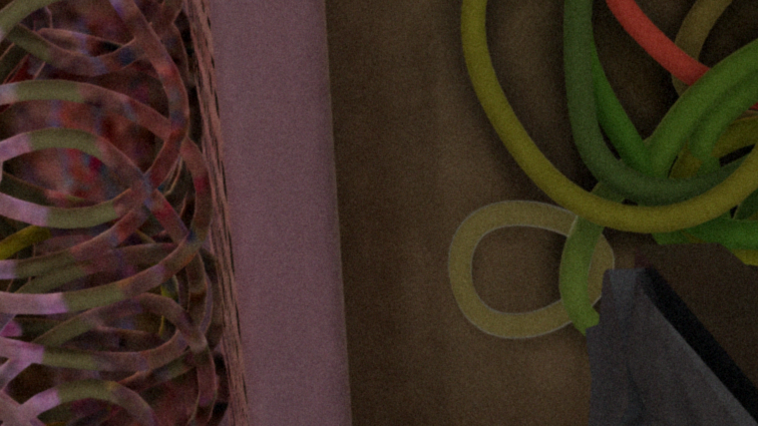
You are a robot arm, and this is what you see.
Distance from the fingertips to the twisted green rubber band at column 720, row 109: 0.090 metres.
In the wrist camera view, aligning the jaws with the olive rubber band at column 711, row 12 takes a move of 0.055 metres right and 0.006 metres up.
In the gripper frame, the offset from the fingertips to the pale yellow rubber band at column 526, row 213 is 0.036 metres right, 0.018 metres down and 0.078 metres forward.
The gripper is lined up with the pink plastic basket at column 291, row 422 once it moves 0.007 metres right and 0.019 metres down.
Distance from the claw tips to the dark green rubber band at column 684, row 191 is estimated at 0.088 metres.
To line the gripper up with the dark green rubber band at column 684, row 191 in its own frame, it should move 0.051 metres right and 0.013 metres down.
